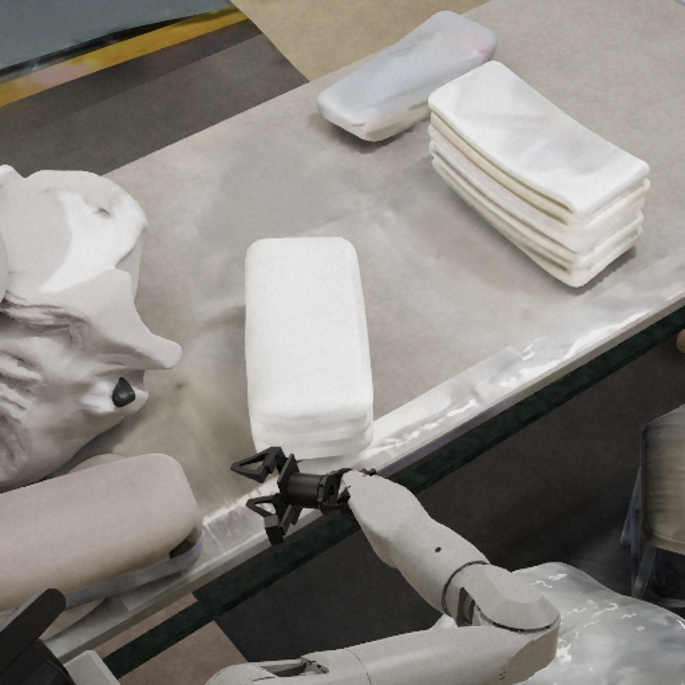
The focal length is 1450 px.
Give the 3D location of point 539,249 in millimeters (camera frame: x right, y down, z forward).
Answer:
(407, -192, 2981)

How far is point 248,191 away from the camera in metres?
3.18

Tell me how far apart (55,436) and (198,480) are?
10.69 inches

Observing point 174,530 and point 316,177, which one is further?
point 316,177

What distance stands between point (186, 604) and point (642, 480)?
1.07m

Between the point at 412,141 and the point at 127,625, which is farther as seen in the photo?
the point at 412,141

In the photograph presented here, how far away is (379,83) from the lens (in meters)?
3.33

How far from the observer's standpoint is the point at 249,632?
10.737 ft

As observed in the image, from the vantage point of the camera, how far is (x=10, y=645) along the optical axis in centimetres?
155.1

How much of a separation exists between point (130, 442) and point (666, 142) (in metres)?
1.45

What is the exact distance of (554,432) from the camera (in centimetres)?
368.2

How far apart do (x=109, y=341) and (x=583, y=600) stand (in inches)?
46.49

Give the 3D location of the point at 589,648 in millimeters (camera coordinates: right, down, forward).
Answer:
(495, 613, 2899)

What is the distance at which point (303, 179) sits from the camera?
3.21 metres

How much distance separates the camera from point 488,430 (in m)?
3.44

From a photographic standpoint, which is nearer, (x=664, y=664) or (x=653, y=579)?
(x=664, y=664)

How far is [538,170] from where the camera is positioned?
290.0cm
